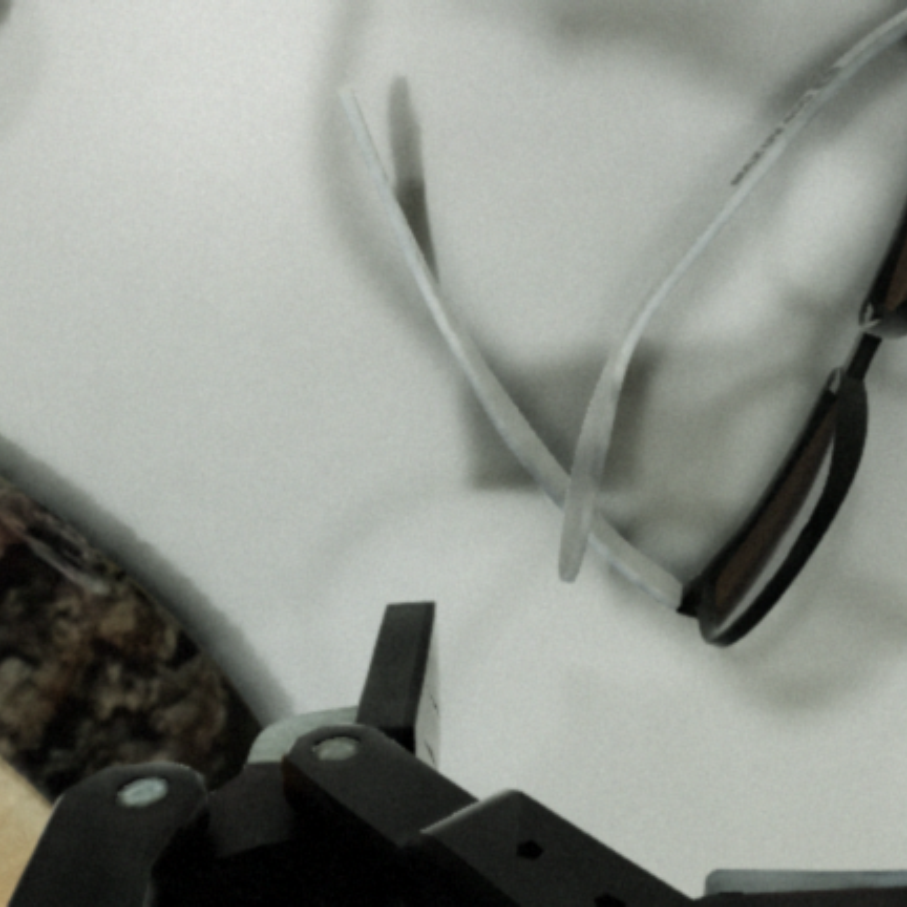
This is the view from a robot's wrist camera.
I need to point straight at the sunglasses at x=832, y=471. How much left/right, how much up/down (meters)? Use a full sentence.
Aiming the tool tip at the sunglasses without moving forward requires 0.027 metres to the right and 0.013 metres up.
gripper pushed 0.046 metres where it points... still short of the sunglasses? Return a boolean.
false
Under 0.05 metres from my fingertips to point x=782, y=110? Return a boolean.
false
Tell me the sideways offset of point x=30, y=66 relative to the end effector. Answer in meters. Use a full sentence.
In the left-right direction, point x=30, y=66 is displaced from the claw by 0.125 metres to the left.
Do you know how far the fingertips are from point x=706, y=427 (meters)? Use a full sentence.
Distance from the claw tips to point x=706, y=427 is estimated at 0.078 metres.
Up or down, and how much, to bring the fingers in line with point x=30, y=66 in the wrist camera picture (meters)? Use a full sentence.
The vertical component of point x=30, y=66's offset from the gripper axis, in the wrist image, is 0.085 metres up.
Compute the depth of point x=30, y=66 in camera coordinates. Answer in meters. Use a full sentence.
Point x=30, y=66 appears at a camera distance of 0.209 metres.
